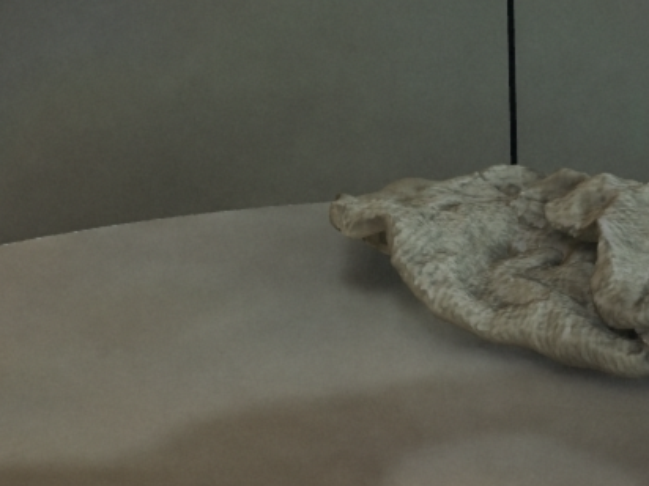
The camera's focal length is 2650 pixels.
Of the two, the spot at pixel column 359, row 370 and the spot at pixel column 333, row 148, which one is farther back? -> spot at pixel column 333, row 148
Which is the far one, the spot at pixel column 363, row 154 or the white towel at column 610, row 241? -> spot at pixel column 363, row 154
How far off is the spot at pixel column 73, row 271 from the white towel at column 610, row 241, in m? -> 0.29
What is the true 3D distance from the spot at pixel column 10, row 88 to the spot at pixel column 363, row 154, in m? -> 0.45
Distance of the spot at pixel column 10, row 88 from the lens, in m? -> 2.35
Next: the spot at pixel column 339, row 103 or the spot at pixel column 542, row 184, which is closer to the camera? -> spot at pixel column 542, row 184
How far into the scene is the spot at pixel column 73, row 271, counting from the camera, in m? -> 1.34
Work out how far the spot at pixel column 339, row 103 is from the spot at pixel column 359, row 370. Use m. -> 0.84
